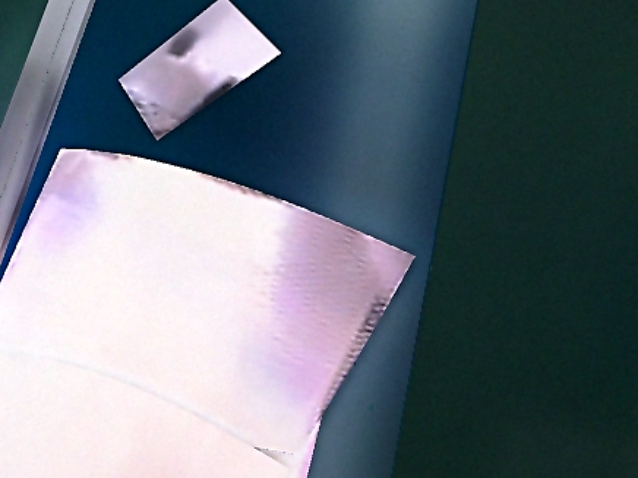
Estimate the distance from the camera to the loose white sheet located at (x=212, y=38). Maybe 94.9cm.
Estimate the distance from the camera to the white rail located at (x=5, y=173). Maybe 86.2cm.
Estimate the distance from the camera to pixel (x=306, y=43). Maybe 96.2cm.
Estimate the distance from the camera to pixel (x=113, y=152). Maybe 89.8cm.
